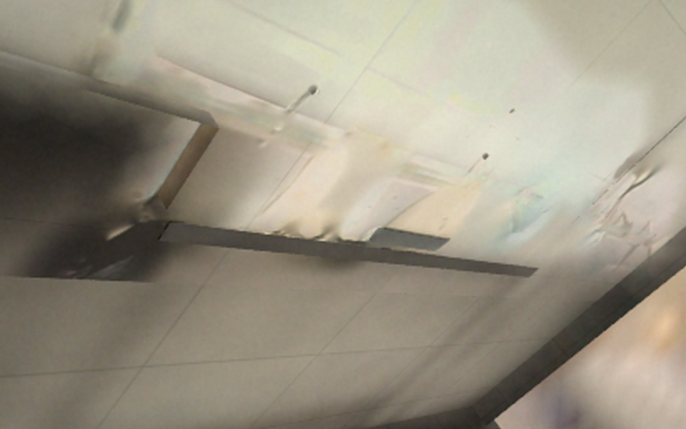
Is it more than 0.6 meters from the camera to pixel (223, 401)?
yep

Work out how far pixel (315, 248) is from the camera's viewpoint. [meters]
The depth is 1.05 meters.

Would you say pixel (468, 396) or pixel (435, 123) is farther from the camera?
Pixel (468, 396) is the farther one.

